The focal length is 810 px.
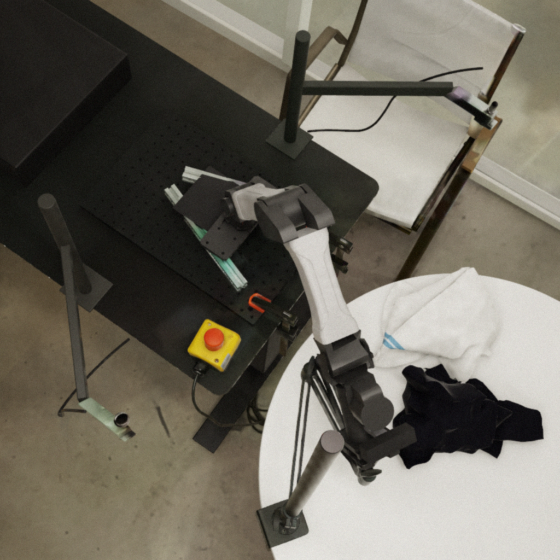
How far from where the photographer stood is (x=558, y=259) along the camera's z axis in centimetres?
267.0

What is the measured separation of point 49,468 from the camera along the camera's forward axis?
2.303m

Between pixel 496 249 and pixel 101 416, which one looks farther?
pixel 496 249

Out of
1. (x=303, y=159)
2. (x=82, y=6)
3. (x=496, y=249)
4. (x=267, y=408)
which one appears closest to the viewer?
(x=303, y=159)

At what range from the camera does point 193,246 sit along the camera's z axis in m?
1.689

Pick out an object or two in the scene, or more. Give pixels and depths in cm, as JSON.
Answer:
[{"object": "black cloth", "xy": [453, 419], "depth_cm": 157.6}, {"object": "red emergency stop button", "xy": [215, 345], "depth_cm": 151.9}, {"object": "white cloth", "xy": [447, 313], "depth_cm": 172.0}]

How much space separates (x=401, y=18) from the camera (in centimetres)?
219.3

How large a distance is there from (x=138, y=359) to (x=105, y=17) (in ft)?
3.319

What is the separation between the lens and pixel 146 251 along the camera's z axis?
1683 millimetres

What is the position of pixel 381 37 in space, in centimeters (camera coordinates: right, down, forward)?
(28.5, -68.1, 226.8)

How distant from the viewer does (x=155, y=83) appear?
1.850 m

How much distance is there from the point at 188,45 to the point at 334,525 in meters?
1.901

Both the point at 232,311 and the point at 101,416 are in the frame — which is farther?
the point at 232,311

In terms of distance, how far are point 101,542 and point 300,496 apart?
1.222 meters

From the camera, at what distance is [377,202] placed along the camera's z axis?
2.228 m

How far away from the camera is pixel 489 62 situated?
7.020 feet

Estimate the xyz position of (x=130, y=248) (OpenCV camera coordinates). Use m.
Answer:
(-0.313, -0.067, 1.692)

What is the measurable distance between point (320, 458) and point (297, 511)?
46.6 cm
